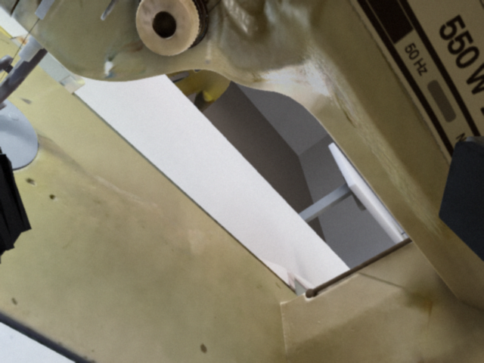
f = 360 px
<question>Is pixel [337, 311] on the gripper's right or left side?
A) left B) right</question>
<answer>B) right</answer>
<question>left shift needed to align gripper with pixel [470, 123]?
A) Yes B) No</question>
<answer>B) No</answer>
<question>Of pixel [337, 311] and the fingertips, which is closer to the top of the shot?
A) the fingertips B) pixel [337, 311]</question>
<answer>A) the fingertips</answer>
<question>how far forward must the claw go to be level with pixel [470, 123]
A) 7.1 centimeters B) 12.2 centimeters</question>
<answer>A) 7.1 centimeters</answer>
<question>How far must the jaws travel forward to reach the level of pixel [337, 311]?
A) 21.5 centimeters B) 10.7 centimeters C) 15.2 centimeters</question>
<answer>C) 15.2 centimeters</answer>
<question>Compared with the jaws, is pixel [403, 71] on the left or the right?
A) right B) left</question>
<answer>A) right</answer>
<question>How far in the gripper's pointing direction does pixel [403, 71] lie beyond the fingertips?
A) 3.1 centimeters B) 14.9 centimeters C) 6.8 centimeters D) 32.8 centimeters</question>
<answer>C) 6.8 centimeters</answer>
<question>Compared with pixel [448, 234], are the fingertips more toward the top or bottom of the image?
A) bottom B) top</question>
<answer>B) top</answer>
